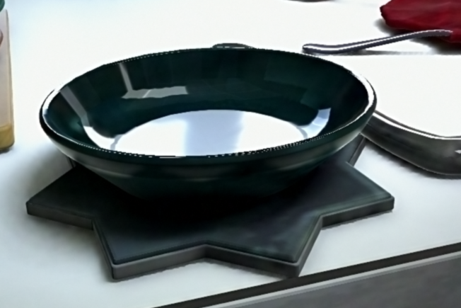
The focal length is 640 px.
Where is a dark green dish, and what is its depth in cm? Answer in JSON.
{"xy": [273, 138], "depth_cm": 26.1}
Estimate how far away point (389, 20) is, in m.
0.46
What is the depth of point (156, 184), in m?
0.20
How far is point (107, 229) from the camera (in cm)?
21.3
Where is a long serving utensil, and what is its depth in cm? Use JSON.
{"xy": [450, 151], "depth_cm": 24.9}
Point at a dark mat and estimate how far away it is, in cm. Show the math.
Position in the image: (164, 238)
Endpoints: (66, 223), (394, 201)
Size in pixels = √((394 - 66)² + (223 - 201)²) = 329 px
True size ≈ 11.7 cm
Distance from the camera = focal length · true size / size in pixels = 640 · 11.7 / 329 = 22.8 cm
